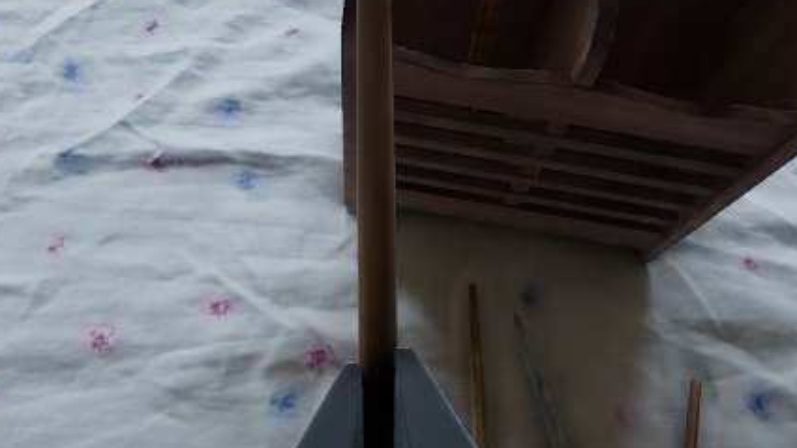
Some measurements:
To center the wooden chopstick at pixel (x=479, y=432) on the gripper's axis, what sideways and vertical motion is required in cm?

3.7 to the right, 12.2 down

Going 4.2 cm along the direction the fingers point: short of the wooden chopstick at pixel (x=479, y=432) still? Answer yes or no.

yes

